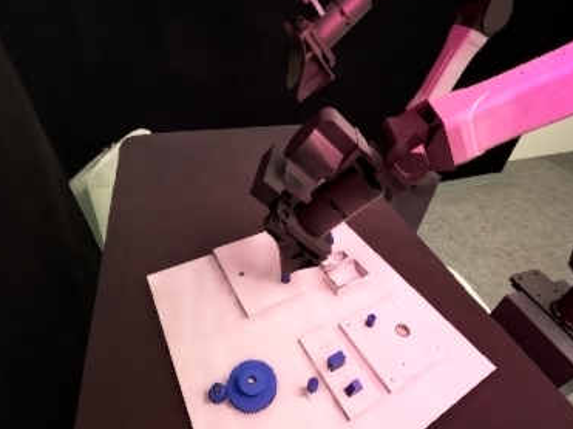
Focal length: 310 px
camera range to the large blue gear at 240,392 (inches) ... 14.6
camera range to the spot at 547,79 (inches) ... 10.5
the spot at 132,358 or the spot at 271,286 nearer camera ... spot at 132,358
the spot at 368,392 distance to camera (inches) ... 14.9
greater camera distance (the spot at 468,275, the spot at 499,343) ... spot at 468,275
depth to the spot at 499,87 (inches) ... 11.2
